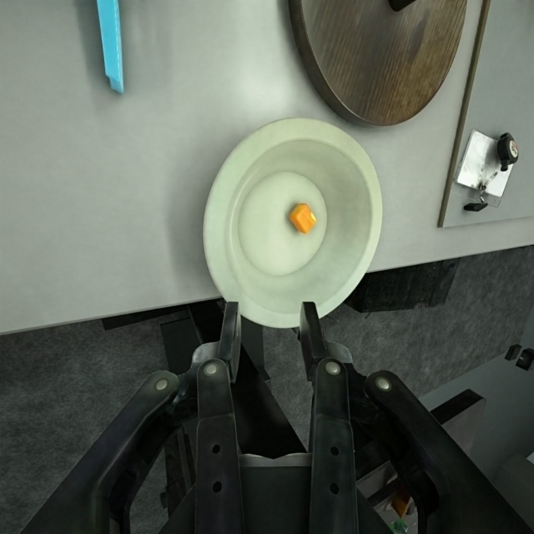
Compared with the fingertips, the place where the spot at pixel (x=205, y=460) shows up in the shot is lower.
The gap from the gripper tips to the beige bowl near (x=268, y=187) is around 107 millimetres.
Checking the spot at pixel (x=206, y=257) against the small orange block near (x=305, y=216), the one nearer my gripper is the spot at pixel (x=206, y=257).
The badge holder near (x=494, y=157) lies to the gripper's right.
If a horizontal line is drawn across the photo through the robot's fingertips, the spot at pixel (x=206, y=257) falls above it.
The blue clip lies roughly 171 millimetres from the fingertips.
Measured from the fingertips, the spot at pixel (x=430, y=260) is 281 millimetres away.
